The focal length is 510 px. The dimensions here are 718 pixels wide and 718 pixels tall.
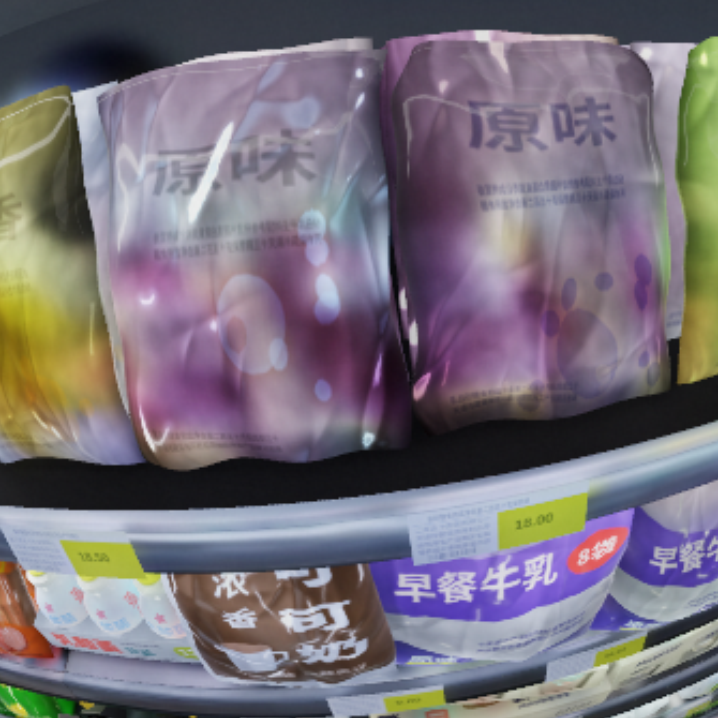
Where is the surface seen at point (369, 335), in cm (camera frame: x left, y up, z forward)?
(-0.5, 1.1, 24.6)

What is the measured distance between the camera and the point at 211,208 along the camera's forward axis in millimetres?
217

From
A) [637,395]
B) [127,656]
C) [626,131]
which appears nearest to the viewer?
[626,131]

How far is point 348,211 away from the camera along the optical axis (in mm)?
227

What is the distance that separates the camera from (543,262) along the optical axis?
0.756 ft

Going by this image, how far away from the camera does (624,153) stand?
0.22m

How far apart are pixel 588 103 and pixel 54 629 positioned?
22.65 inches

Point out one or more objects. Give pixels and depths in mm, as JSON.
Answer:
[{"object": "snack bag", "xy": [316, 348], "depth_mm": 242}]

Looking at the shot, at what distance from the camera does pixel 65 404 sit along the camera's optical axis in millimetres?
246

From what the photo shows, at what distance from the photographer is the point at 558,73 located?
0.21 m

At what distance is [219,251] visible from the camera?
22.4 centimetres

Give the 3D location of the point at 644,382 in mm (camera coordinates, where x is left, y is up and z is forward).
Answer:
(-164, -18, 261)

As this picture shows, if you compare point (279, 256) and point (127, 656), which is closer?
point (279, 256)

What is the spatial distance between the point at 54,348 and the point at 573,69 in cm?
30.6

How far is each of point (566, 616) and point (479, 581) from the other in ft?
0.29

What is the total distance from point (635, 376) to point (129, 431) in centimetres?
29.0

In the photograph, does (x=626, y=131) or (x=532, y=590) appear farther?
(x=532, y=590)

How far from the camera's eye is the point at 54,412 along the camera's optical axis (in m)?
0.25
